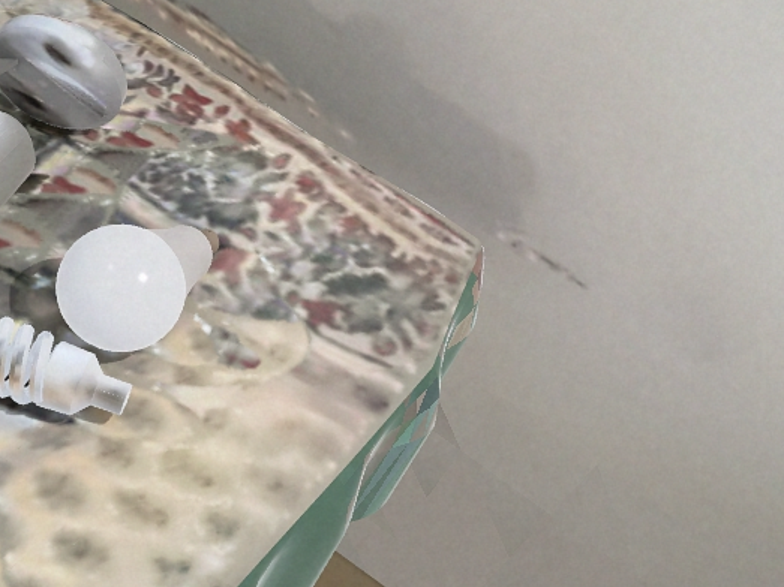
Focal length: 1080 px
<question>Can you estimate how wide the white bulb seen at (x=113, y=283) actually is?</question>
<answer>Best guess: 9.3 cm.</answer>
<question>Which has the lower depth value, the white bulb seen at (x=113, y=283) or the white spotlight fixture seen at (x=72, y=83)?</question>
<answer>The white bulb.</answer>
